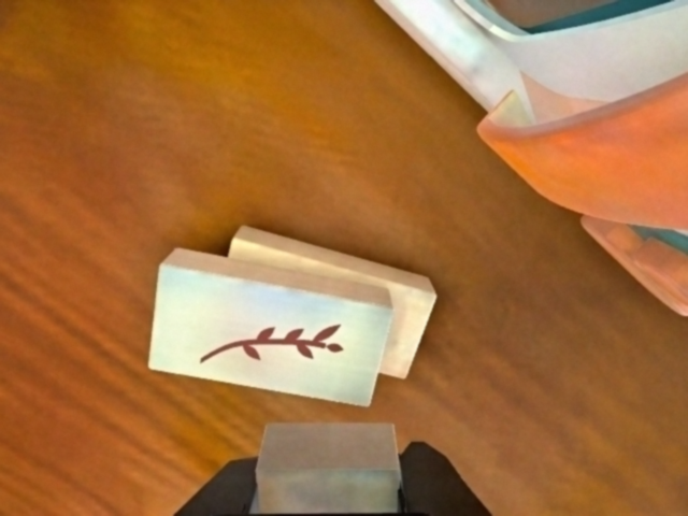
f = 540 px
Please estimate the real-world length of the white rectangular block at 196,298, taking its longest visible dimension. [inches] 2.4 inches
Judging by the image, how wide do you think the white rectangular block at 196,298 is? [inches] 1.3 inches
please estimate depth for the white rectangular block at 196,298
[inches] 5.5 inches
